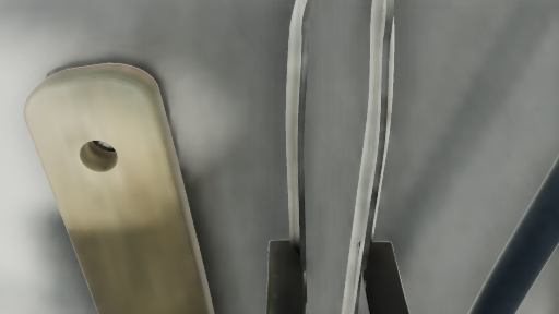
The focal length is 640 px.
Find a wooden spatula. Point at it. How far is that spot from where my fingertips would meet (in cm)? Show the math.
Where the fingertips would meet: pixel (327, 275), depth ≈ 13.8 cm
Wooden spatula: pixel (108, 196), depth ≈ 13.7 cm
Ahead = object depth - fingertip depth = 13.7 - 13.8 = -0.1 cm
Right of the fingertips ≈ -4.7 cm
Down from the fingertips ≈ -1.7 cm
Total distance = √(ahead² + right² + down²) = √((-0.1)² + (-4.7)² + (-1.7)²) = 5.0 cm
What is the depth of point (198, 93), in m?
0.137
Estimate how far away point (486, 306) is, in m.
0.128
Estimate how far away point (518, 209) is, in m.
0.153
